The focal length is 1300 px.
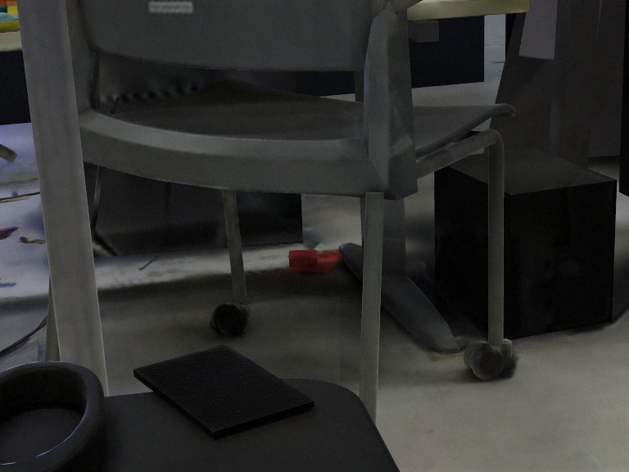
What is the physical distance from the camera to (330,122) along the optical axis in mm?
1853

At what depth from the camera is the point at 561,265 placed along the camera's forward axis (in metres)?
2.13

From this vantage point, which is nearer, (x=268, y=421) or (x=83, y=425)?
(x=83, y=425)

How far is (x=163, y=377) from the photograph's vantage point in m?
0.31

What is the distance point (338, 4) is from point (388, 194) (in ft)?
0.75

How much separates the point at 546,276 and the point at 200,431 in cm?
188.3

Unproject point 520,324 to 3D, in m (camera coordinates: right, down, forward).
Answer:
(0.339, 0.146, 2.135)

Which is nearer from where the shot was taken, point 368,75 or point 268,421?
point 268,421

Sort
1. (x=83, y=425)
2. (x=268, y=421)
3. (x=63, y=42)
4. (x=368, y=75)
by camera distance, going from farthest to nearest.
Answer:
1. (x=368, y=75)
2. (x=63, y=42)
3. (x=268, y=421)
4. (x=83, y=425)

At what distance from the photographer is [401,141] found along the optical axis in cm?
153.5

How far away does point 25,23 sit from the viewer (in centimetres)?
67.7

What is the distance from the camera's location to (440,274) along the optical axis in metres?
2.33

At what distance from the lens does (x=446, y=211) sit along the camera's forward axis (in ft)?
7.46

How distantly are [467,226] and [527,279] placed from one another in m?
0.16

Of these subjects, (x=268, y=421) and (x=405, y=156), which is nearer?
(x=268, y=421)

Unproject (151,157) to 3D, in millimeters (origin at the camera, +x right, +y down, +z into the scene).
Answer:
(-204, -98, 1629)

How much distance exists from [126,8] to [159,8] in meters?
0.06

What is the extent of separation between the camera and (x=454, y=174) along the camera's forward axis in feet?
7.31

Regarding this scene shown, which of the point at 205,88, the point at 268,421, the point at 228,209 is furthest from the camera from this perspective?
the point at 228,209

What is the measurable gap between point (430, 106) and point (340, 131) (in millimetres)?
181

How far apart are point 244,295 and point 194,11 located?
2.463 feet

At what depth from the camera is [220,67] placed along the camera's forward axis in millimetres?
1569

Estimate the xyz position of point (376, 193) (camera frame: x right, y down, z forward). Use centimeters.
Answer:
(7.3, -5.0, 152.5)
